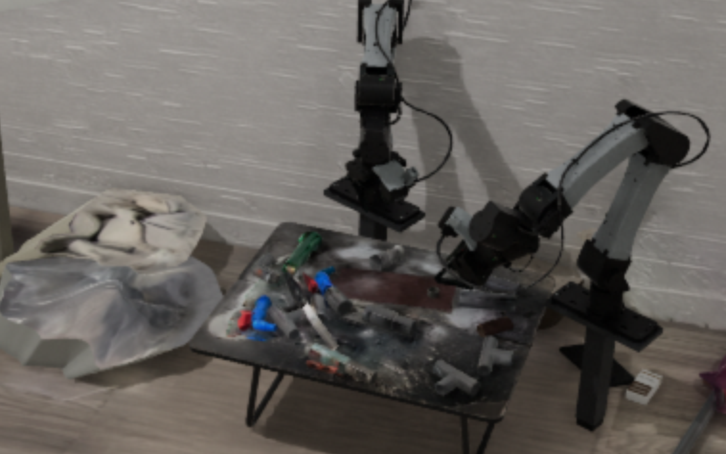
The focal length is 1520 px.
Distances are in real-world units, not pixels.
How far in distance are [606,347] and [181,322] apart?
0.87 m

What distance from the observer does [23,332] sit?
3.09 m

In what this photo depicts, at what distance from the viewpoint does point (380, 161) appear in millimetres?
2796

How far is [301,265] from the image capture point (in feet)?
9.79

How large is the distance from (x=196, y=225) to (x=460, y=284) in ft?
2.82

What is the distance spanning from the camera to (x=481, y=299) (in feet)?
9.39

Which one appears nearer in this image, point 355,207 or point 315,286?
point 315,286

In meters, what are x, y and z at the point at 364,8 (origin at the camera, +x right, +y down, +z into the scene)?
(0.004, -0.424, 2.945)

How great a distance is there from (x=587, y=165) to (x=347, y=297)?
0.56 metres

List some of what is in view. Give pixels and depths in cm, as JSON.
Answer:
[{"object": "reddish-brown flat sheet", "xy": [357, 278], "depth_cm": 295.0}, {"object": "translucent plastic bag", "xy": [41, 330], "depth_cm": 305.6}]

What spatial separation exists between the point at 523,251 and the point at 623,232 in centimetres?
21.8

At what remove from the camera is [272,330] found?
109.80 inches

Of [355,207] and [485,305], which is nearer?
[485,305]

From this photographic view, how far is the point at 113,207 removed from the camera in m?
3.41

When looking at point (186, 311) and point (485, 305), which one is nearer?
point (485, 305)

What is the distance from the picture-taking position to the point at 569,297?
2.87 meters

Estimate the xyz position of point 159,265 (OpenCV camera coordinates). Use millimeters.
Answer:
(-439, 83, 3305)

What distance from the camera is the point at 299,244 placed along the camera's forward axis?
119.32 inches
